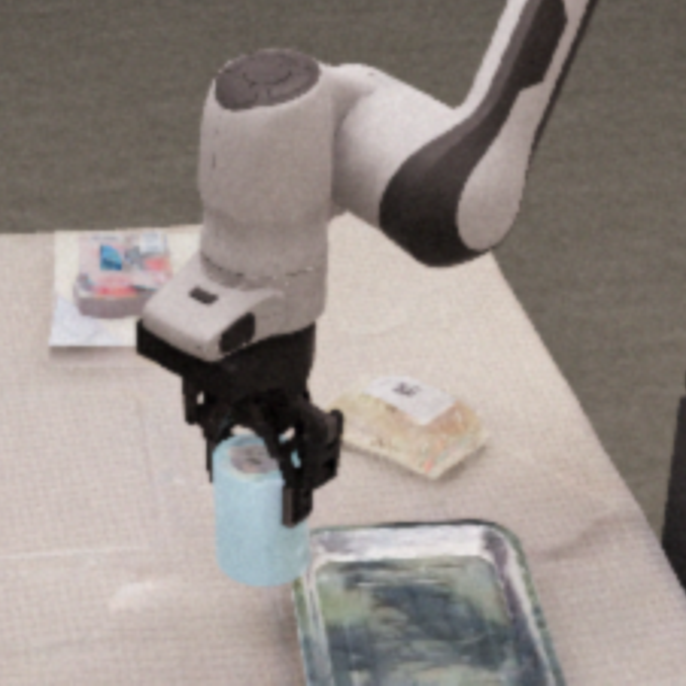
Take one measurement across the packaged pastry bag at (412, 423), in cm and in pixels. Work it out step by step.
Actual size ≈ 12.5 cm
Opposite edges: (340, 394), (476, 449)
Apparent size = √((476 - 340)² + (449 - 394)²) = 147 px
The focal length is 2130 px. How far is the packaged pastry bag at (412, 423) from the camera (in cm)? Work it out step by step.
Distance = focal length × actual size / apparent size = 2130 × 12.5 / 147 = 181.1 cm
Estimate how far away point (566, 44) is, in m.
1.412
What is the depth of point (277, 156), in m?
1.367
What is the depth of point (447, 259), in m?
1.397
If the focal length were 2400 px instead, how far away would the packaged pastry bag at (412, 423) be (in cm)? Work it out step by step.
Distance = focal length × actual size / apparent size = 2400 × 12.5 / 147 = 204.1 cm
